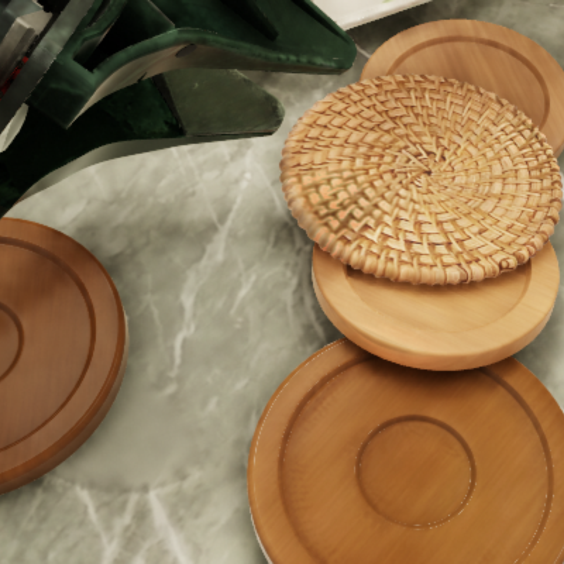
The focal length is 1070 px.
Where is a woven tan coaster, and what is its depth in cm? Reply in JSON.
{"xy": [494, 181], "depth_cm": 41.2}
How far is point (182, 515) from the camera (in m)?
0.35
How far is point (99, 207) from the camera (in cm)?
42.2
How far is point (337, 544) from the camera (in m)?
0.34
